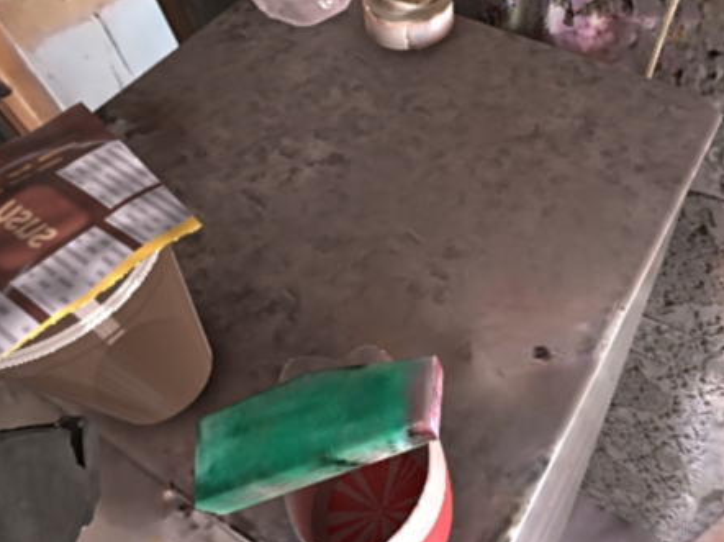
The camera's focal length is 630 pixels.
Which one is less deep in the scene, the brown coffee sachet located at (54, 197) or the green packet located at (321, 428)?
the green packet
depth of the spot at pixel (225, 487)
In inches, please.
5.6 in
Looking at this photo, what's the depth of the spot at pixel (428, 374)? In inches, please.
5.7 in
